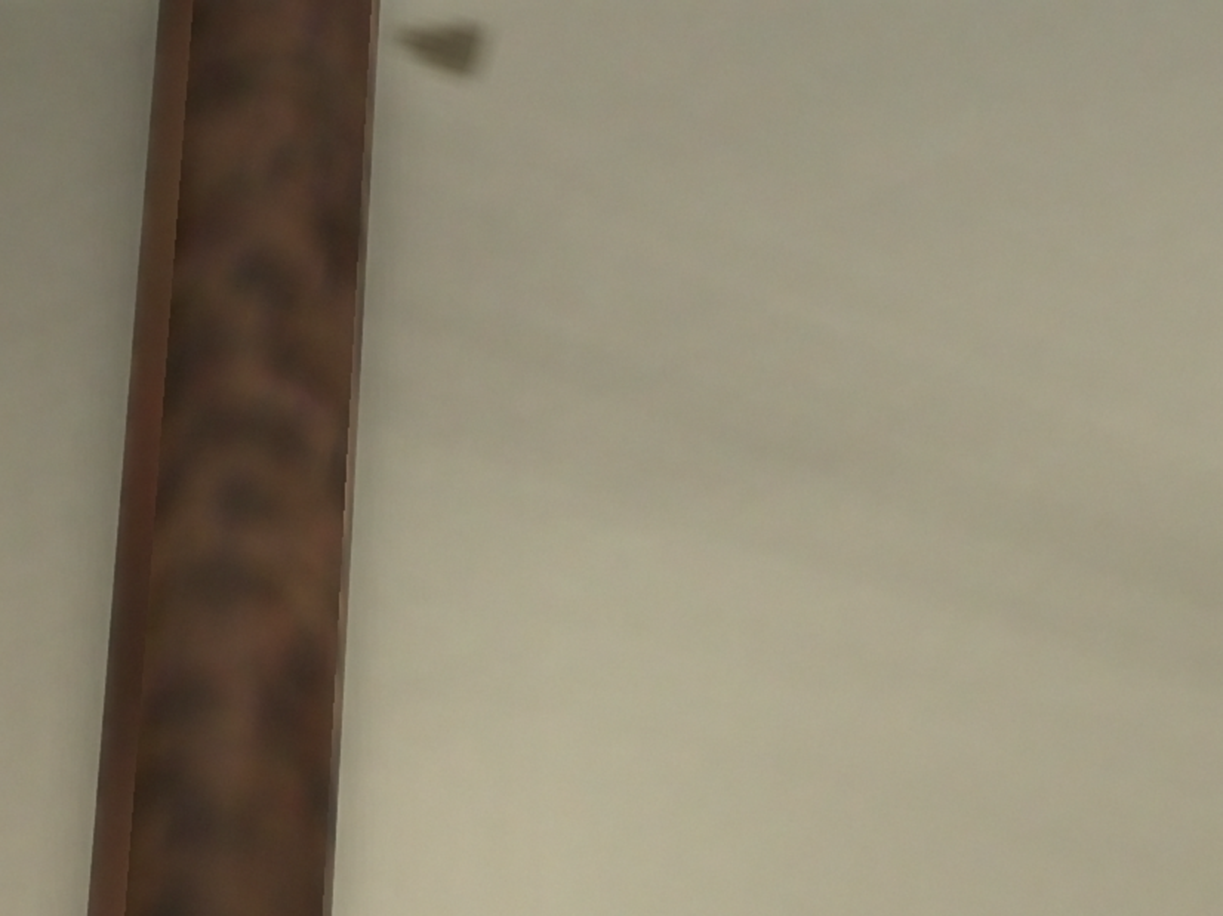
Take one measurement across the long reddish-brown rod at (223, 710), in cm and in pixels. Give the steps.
Real size: about 1.9 cm
Endpoints: (103, 704), (341, 717)
Apparent size = sqrt((341 - 103)^2 + (717 - 704)^2) = 238 px
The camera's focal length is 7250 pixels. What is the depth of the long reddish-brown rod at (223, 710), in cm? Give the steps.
Distance from the camera = focal length * real size / apparent size = 7250 * 1.9 / 238 = 57.9 cm
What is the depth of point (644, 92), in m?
0.635
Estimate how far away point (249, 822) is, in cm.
55.4
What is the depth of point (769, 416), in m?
0.615
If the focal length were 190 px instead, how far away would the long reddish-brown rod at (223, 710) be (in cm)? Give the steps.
Distance from the camera = focal length * real size / apparent size = 190 * 1.9 / 238 = 1.5 cm
